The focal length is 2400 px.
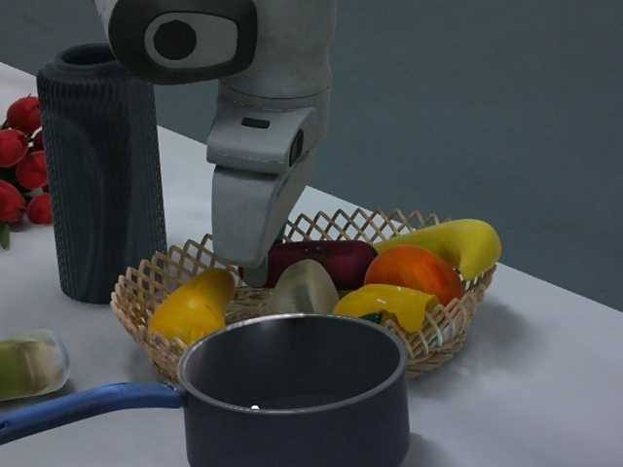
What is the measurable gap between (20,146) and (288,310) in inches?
17.21

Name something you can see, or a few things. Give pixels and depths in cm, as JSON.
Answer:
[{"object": "saucepan", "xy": [308, 406], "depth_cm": 179.0}, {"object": "tan wicker basket", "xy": [155, 356], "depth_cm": 183.9}, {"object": "green leafy vegetable", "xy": [30, 367], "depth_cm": 184.7}]

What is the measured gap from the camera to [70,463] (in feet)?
5.785

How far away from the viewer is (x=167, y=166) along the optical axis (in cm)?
232.0

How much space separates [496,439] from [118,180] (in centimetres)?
41.8

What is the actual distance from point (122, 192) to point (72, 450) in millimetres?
282

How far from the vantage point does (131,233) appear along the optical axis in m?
2.002

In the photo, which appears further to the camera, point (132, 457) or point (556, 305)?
point (556, 305)

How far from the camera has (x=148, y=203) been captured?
200.5 centimetres

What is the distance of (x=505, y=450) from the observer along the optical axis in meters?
1.740

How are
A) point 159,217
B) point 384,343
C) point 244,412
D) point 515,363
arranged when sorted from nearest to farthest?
point 244,412
point 384,343
point 515,363
point 159,217

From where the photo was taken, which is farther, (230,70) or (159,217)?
(159,217)

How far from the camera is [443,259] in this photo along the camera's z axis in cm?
191.6

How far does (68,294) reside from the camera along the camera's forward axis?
2038 mm

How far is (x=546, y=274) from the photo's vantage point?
388.0cm

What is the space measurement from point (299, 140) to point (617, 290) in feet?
6.711

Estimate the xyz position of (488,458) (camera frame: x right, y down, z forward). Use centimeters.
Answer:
(12.7, 16.3, 173.0)

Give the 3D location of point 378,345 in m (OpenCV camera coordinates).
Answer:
(0.048, 0.082, 1.741)
